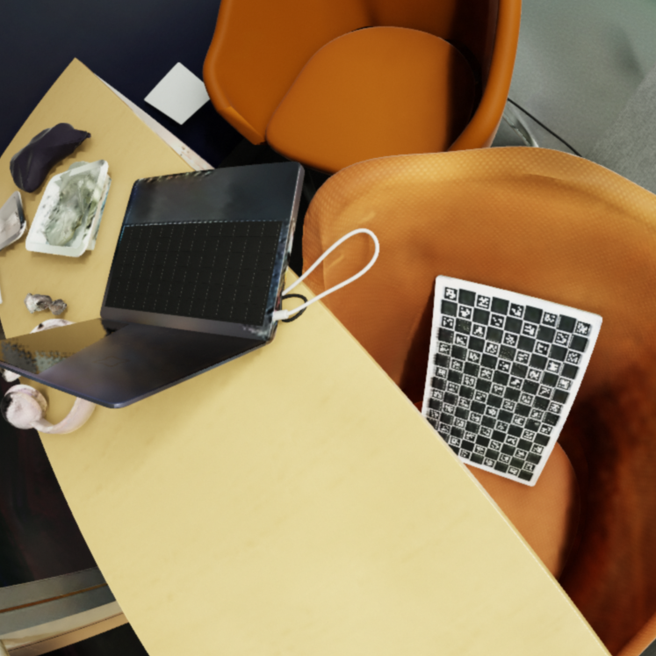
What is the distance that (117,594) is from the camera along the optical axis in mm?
464

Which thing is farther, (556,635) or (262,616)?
(262,616)

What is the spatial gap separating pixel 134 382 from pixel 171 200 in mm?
314

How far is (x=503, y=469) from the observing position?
605 mm

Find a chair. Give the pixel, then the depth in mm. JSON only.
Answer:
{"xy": [340, 56], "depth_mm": 869}

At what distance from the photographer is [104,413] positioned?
0.524 m

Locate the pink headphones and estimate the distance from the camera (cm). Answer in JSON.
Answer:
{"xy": [23, 407], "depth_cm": 51.7}

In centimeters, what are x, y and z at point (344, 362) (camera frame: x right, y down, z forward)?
(1.6, 3.3, 43.0)

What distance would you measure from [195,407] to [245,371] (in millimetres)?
76

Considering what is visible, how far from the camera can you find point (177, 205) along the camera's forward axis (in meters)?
0.527

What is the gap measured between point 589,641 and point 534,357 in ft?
1.040

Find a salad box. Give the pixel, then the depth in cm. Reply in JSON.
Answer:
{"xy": [71, 234], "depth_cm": 59.0}

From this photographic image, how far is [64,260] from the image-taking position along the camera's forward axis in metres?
0.617

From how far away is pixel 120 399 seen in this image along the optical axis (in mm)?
272

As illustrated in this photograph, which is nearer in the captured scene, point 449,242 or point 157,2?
point 449,242

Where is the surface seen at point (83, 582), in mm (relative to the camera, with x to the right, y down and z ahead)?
(-330, 371, 488)

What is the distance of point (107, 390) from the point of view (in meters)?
0.285

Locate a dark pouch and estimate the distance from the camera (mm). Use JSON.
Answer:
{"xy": [30, 176], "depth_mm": 651}

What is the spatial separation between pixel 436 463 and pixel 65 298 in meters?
0.574

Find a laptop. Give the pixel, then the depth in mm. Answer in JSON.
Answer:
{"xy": [174, 251], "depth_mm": 513}

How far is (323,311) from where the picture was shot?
0.447 meters

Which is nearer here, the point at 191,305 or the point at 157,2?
the point at 191,305

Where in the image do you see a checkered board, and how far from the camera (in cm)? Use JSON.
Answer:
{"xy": [496, 346], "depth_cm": 51.0}
